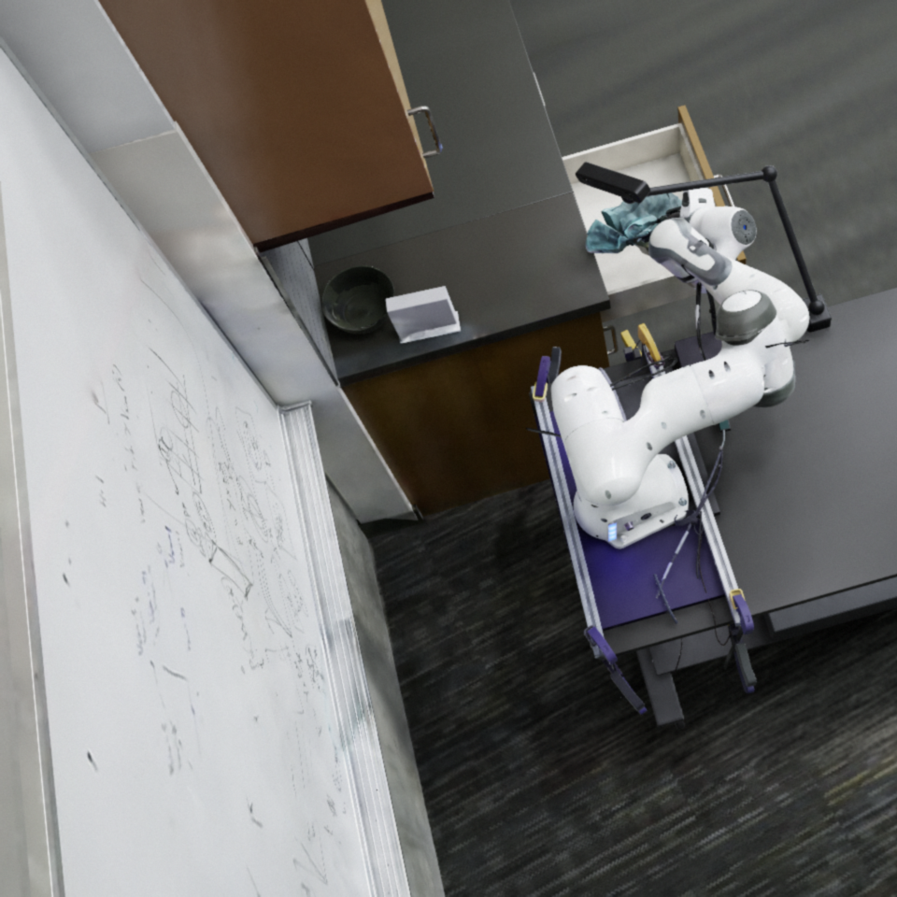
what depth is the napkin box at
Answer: Depth: 2.70 m.
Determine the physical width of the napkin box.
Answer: About 0.14 m, judging by the image.
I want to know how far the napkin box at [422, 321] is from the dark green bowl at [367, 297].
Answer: roughly 0.17 m
